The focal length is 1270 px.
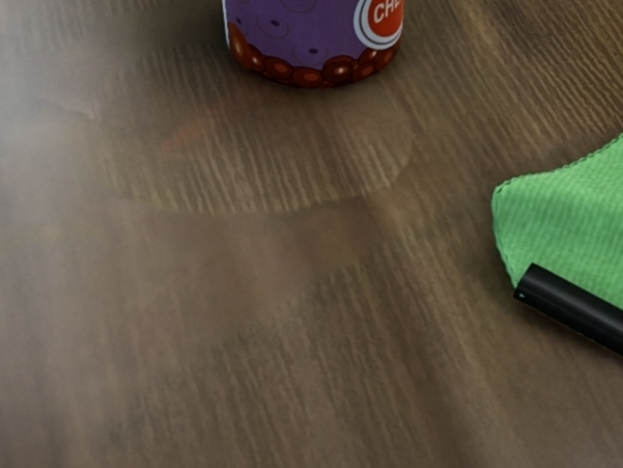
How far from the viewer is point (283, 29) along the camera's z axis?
0.403 m

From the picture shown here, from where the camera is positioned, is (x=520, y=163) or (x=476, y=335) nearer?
(x=476, y=335)

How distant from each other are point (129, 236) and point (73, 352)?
0.044 m

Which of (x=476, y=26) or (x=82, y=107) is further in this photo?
(x=476, y=26)

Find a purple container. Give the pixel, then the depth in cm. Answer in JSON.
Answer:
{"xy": [357, 0], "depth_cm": 39.6}

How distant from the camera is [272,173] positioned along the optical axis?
393 mm

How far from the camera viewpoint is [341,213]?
15.00 inches

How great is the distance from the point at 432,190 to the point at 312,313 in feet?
0.201

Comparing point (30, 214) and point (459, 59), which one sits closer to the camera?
point (30, 214)

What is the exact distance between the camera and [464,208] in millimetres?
382

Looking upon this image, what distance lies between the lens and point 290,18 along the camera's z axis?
1.308ft

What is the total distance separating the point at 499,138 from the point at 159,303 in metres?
0.123

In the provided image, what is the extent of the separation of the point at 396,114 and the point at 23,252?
126mm

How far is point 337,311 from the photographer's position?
1.162ft

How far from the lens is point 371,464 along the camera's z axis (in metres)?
0.320

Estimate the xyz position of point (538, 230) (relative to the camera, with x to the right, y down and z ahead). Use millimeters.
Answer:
(64, -1, 357)

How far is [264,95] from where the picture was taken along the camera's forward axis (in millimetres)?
419

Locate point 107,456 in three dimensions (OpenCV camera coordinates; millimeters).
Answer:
(-51, 55, 322)
